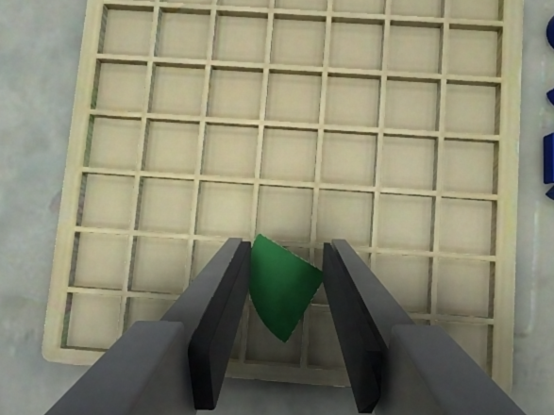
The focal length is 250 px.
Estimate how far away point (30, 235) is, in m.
0.129
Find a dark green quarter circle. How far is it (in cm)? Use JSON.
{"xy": [284, 303], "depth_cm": 7.7}
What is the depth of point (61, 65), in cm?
13.4
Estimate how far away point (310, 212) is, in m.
0.124
